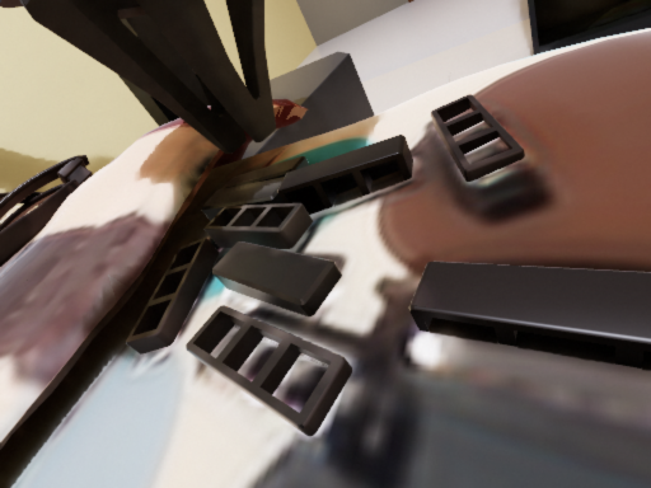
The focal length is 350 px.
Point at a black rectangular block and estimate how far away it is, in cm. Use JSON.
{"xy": [212, 327], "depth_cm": 9.0}
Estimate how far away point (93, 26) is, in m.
0.11
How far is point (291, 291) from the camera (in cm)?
8.3
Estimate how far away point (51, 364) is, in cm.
10.1
